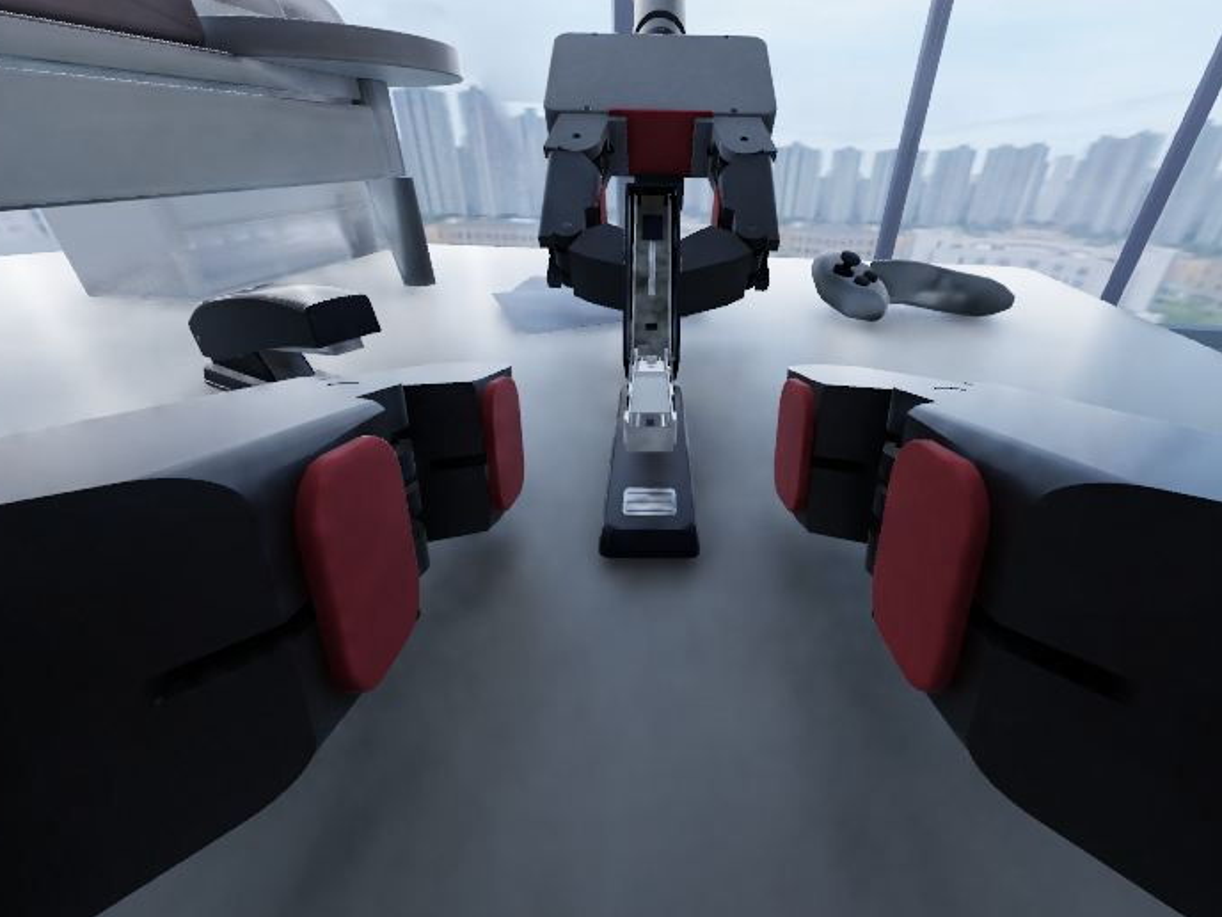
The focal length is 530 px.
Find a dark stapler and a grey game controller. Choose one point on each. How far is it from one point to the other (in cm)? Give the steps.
Dark stapler: at (640, 514), depth ≈ 16.5 cm
Grey game controller: at (931, 288), depth ≈ 39.5 cm
Offset in the image plane ≈ 26.7 cm
Depth offset = 39.5 - 16.5 = 23.0 cm
Distance = √(offset in the image plane² + depth offset²) = √(26.7² + 23.0²) = 35.2 cm
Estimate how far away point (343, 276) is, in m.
0.500
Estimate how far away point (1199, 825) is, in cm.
5.0
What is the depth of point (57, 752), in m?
0.047
